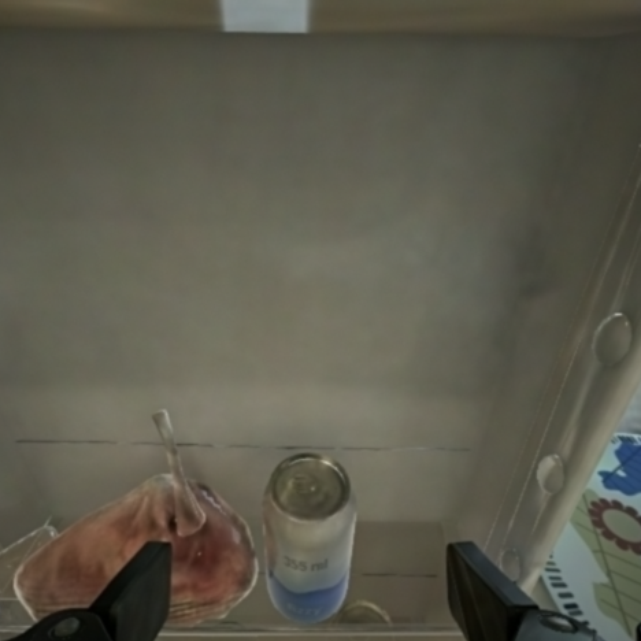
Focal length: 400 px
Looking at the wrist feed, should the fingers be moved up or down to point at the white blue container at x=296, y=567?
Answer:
Needs to go down.
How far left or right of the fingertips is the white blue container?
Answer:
Estimate: 0.3 inches to the left.
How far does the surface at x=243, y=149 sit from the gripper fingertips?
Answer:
About 7.7 inches straight-line.
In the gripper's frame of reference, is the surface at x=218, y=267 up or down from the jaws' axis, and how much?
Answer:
Looks like 5.0 inches up.
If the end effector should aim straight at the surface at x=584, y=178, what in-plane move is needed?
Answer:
Roughly 5.6 inches to the right and 6.3 inches up.
